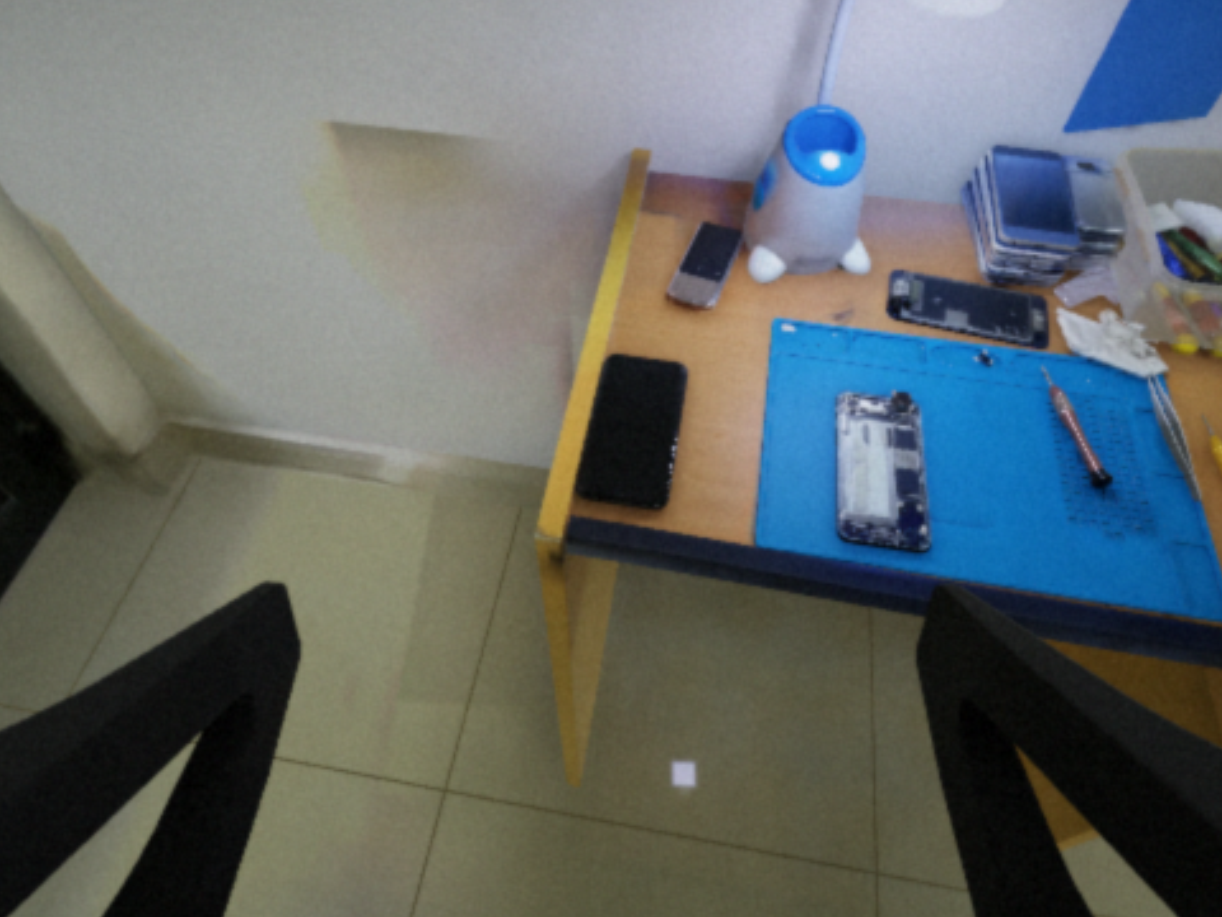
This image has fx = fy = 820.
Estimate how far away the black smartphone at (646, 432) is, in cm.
63.6
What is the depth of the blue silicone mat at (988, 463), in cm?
60.3
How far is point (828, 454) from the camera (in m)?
0.63
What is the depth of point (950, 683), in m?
0.10
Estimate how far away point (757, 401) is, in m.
0.66
